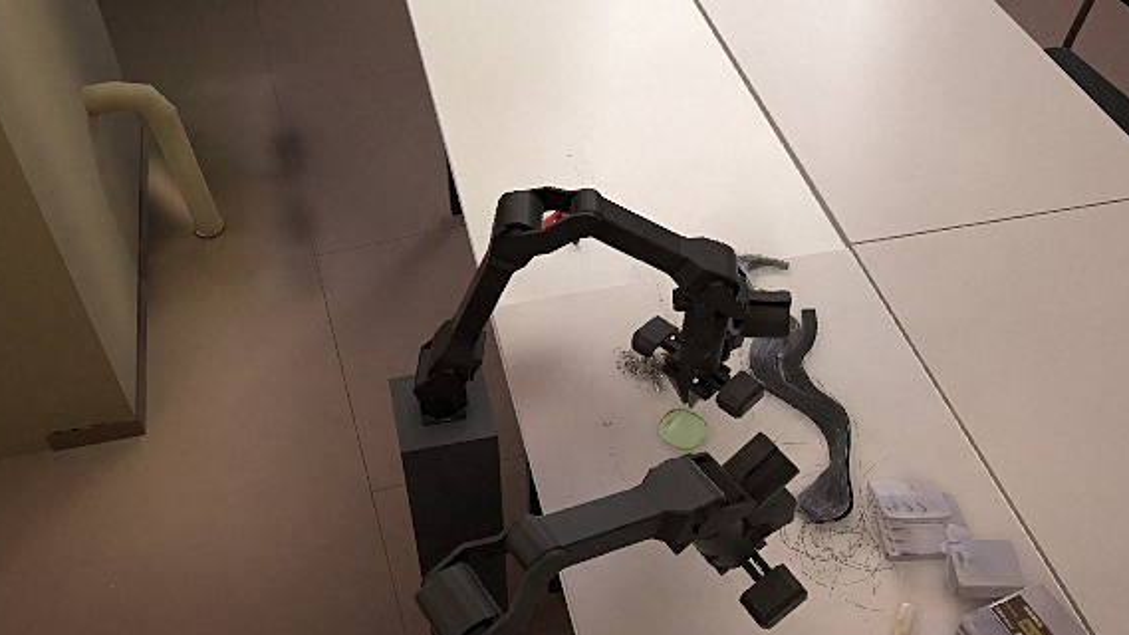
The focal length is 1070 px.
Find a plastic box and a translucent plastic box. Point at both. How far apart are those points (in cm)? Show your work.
Plastic box: at (993, 554), depth ≈ 132.9 cm
Translucent plastic box: at (903, 546), depth ≈ 135.4 cm
Gap across the image ≈ 10.2 cm
Depth gap = 135.4 - 132.9 = 2.5 cm
Total distance = sqrt(gap across the image^2 + depth gap^2) = sqrt(10.2^2 + 2.5^2) = 10.5 cm
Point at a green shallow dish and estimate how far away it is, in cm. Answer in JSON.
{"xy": [671, 429], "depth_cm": 150.9}
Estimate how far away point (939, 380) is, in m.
1.557
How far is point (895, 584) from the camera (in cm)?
134.0
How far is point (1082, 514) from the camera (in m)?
1.397
